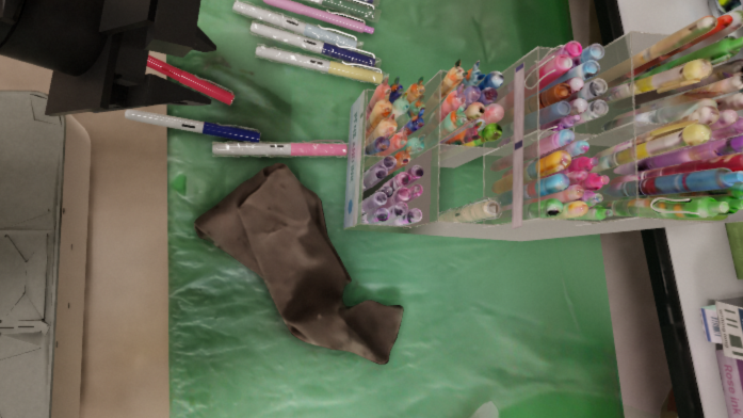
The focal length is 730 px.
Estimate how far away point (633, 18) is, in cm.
66.5
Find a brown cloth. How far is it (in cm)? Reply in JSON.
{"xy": [269, 209], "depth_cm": 71.1}
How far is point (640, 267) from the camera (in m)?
1.161
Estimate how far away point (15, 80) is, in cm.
123.4
